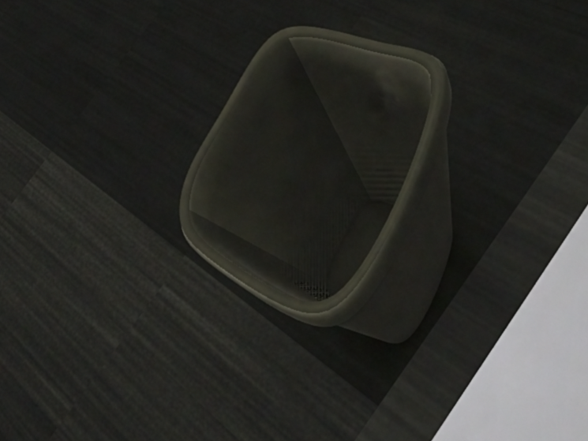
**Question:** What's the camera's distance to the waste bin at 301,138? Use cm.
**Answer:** approx. 88.6 cm

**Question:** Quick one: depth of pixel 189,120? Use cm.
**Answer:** approx. 137.8 cm

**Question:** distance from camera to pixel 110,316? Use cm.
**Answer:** approx. 127.0 cm

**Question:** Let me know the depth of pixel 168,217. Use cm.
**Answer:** approx. 130.6 cm

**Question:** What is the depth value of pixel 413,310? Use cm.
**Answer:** approx. 92.7 cm

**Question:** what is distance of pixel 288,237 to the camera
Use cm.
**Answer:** approx. 94.9 cm

